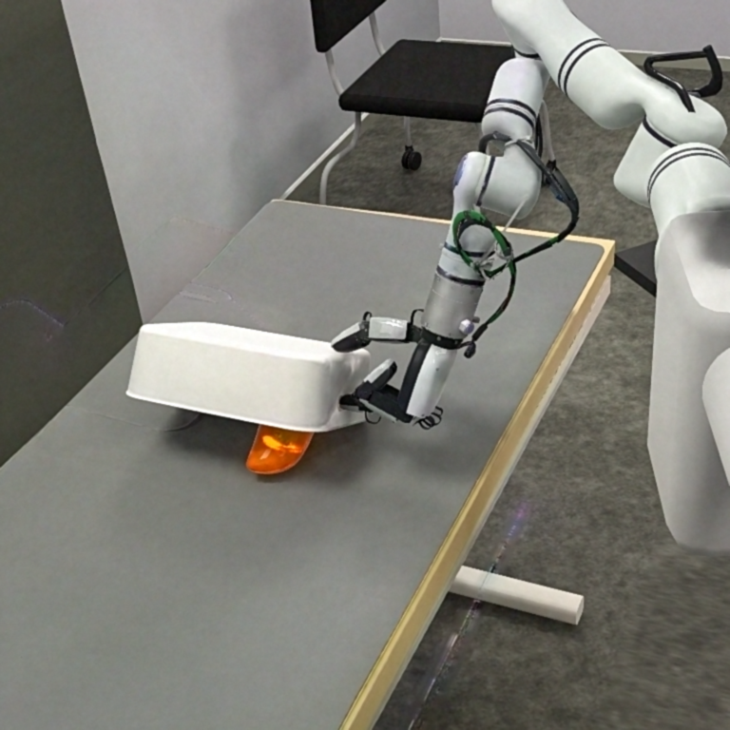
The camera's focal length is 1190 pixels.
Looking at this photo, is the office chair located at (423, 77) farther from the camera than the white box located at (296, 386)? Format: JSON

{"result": true}

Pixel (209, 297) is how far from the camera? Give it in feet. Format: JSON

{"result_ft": 6.1}

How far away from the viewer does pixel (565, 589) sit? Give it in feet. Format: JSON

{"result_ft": 7.6}

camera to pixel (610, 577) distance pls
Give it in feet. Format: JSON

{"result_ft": 7.7}

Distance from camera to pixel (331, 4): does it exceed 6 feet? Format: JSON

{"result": true}

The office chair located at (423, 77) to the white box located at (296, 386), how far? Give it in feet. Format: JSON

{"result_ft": 6.8}

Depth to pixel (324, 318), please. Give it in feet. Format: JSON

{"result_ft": 5.8}

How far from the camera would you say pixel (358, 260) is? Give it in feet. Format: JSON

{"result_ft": 6.2}

